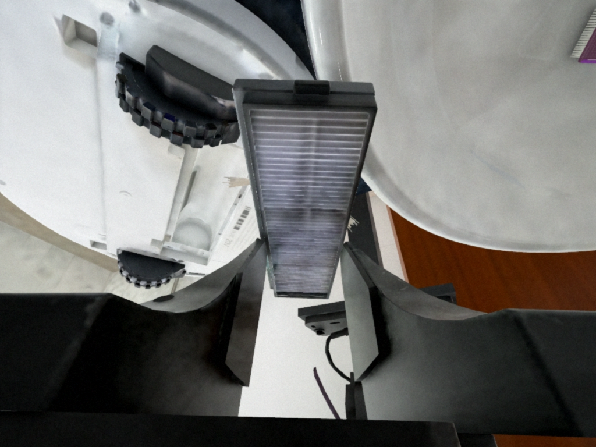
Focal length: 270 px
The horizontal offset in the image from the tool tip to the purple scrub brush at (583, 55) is 8 in right.
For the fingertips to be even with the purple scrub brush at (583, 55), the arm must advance 5 in.
